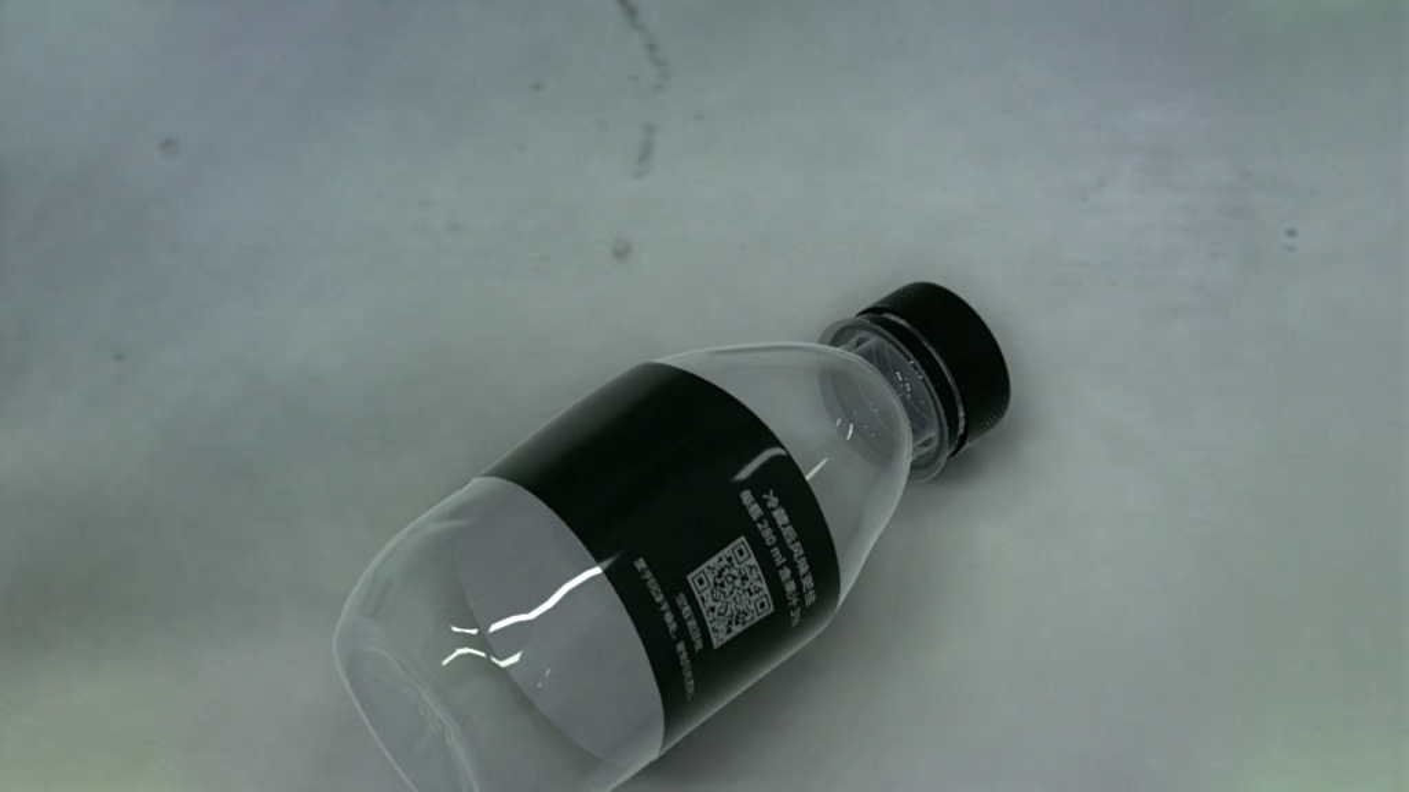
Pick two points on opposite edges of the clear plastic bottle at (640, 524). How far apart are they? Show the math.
Physical size ≈ 5.9 cm
Opposite edges: (558, 414), (755, 680)
Size in the image = √((755 − 558)² + (680 − 414)²) = 331 px
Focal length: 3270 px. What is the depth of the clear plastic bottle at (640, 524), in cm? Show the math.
Distance from the camera = focal length × physical size ÷ size in the image = 3270 × 5.9 ÷ 331 = 58.3 cm
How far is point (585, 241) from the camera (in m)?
0.656
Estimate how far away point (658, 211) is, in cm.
65.9
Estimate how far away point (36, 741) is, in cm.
61.3
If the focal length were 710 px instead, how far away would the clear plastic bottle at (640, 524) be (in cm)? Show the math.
Distance from the camera = focal length × physical size ÷ size in the image = 710 × 5.9 ÷ 331 = 12.7 cm
